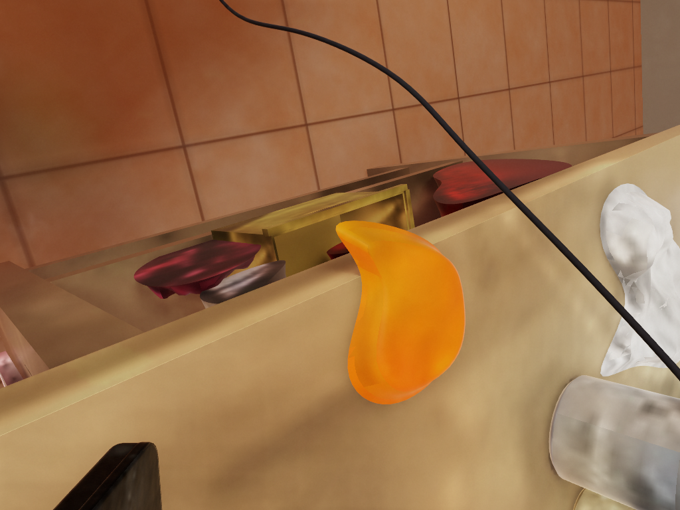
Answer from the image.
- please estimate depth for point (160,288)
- 570 millimetres
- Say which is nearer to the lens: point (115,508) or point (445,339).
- point (115,508)
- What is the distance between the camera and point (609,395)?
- 338 millimetres
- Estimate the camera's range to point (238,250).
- 663 millimetres
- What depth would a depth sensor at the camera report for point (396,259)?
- 215 millimetres
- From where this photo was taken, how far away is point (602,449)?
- 321 millimetres
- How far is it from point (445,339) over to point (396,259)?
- 52 millimetres
